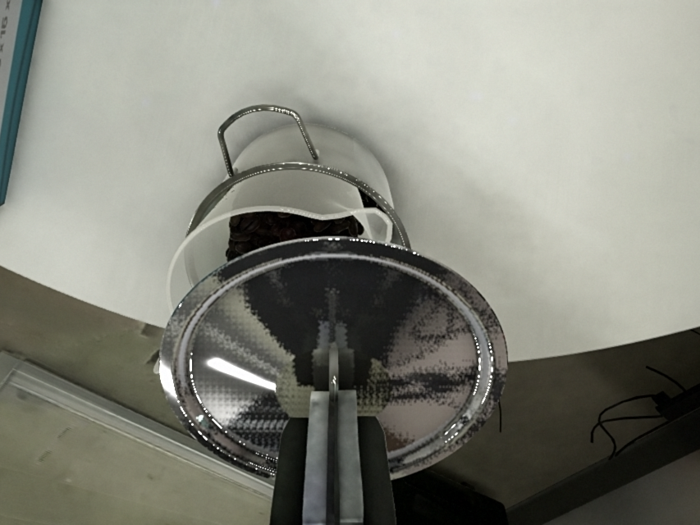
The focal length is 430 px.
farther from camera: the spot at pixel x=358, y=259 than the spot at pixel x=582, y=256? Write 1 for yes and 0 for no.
0
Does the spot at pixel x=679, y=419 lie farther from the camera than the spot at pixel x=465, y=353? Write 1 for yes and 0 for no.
1
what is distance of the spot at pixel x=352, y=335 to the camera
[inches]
approximately 4.5 in
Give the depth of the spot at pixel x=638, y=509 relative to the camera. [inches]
approximately 56.2 in
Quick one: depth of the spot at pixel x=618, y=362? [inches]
approximately 52.2 in
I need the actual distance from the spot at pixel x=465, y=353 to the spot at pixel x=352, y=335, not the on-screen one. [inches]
approximately 1.3 in
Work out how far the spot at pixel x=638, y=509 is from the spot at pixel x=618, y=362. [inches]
approximately 20.6 in
